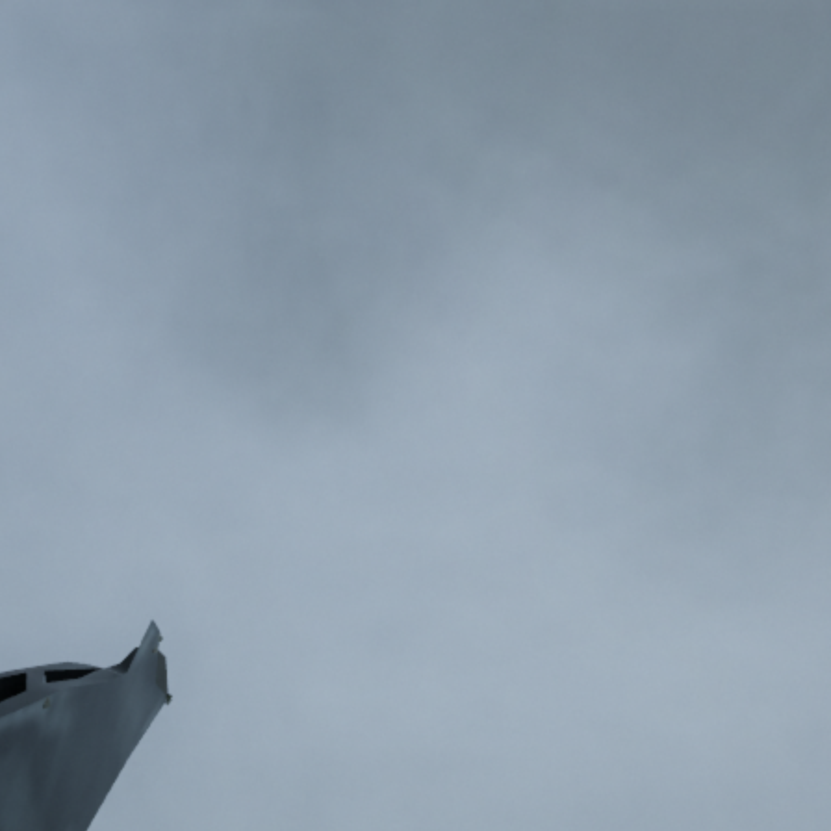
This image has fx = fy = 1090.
Distance from the claw tips to the spot at (674, 624) is estimated at 5 centimeters.
